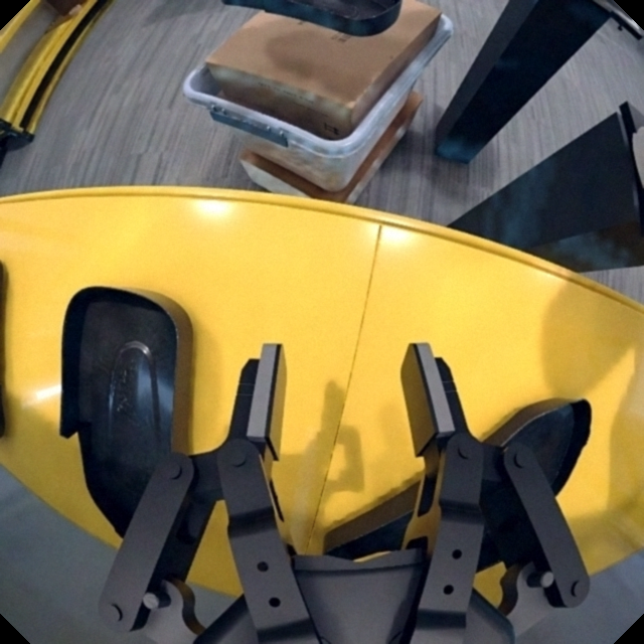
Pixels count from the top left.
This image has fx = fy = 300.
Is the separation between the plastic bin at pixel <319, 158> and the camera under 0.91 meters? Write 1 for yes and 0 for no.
1
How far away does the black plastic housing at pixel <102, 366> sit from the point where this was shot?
roughly 0.247 meters
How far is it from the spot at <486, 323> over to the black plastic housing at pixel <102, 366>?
roughly 0.375 meters
